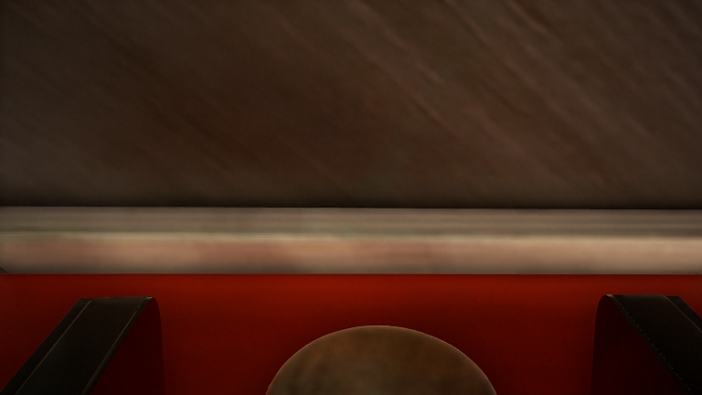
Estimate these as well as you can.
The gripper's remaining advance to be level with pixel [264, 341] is 2.7 centimeters.
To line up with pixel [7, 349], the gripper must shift left.
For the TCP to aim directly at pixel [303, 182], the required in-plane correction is 1.0 centimeters to the left and 0.8 centimeters up.
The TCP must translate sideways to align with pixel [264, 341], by 1.4 centimeters to the left.
